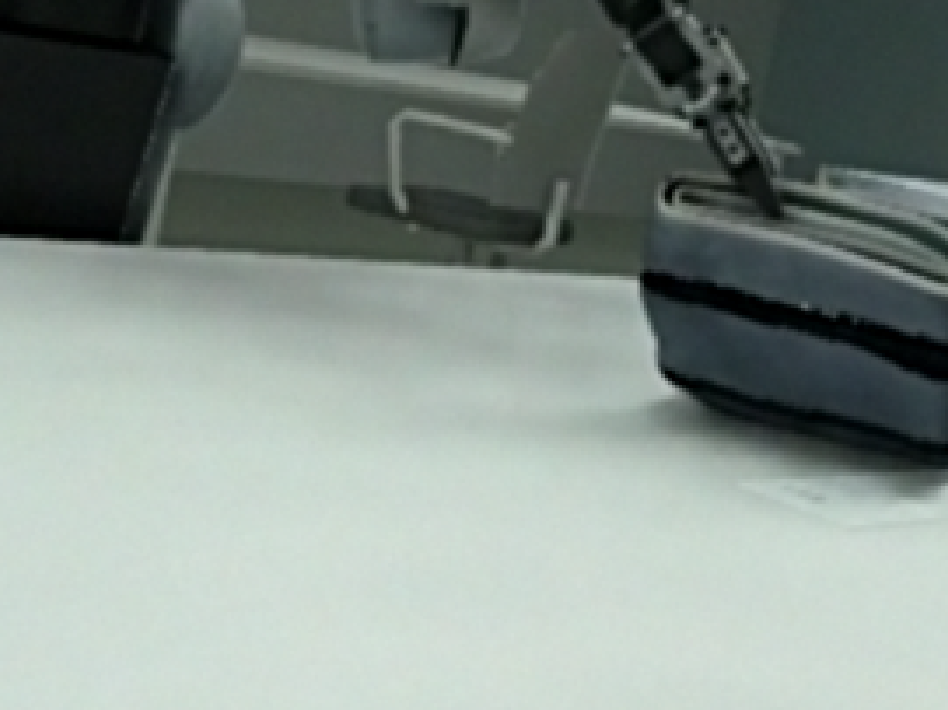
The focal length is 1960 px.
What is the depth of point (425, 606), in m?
0.681
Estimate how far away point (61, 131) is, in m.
1.331
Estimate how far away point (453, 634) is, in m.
0.656
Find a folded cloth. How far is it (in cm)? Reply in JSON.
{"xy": [918, 365], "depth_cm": 102.8}
